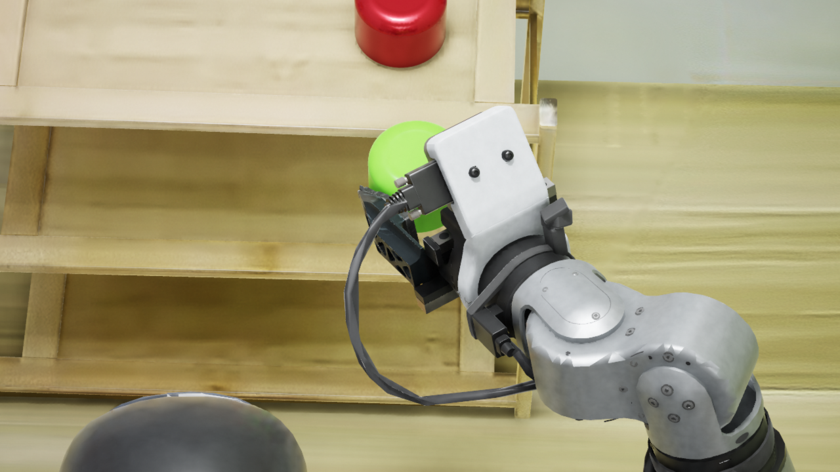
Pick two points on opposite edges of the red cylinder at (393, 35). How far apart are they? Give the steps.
Real span ~ 5.0 cm
Endpoints: (355, 35), (444, 37)
Span in pixels = sqrt((444 - 355)**2 + (37 - 35)**2) = 89 px
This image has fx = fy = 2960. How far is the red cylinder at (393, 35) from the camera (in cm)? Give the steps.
Depth = focal length * real span / span in pixels = 2960 * 5.0 / 89 = 166.3 cm
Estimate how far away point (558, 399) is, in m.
1.455
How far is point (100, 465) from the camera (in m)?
1.228
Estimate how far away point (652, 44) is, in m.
1.995
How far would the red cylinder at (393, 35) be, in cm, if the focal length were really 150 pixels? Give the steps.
Depth = focal length * real span / span in pixels = 150 * 5.0 / 89 = 8.4 cm
